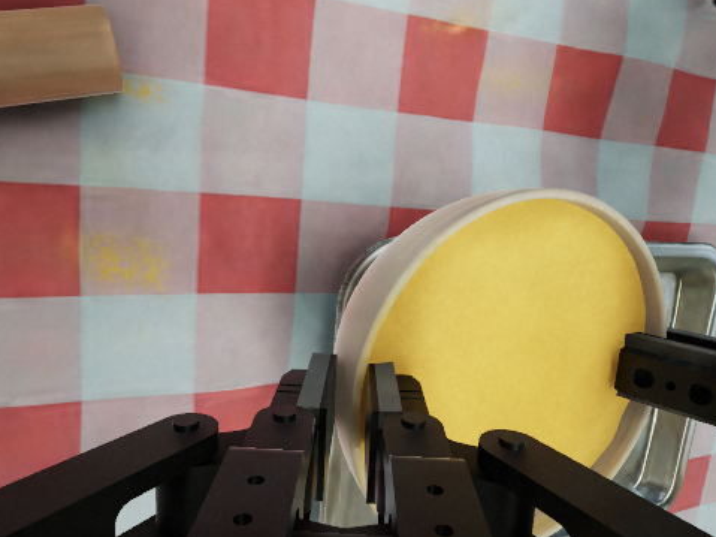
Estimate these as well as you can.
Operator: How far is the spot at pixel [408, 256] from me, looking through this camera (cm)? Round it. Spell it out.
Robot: fourteen centimetres
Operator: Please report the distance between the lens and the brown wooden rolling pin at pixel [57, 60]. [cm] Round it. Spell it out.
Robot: sixteen centimetres
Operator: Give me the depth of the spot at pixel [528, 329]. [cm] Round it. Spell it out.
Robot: seventeen centimetres
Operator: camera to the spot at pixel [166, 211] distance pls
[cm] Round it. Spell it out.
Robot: twenty-one centimetres
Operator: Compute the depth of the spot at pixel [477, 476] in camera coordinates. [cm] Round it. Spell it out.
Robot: ten centimetres
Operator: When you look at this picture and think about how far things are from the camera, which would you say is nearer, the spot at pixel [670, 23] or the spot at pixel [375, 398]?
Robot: the spot at pixel [375, 398]
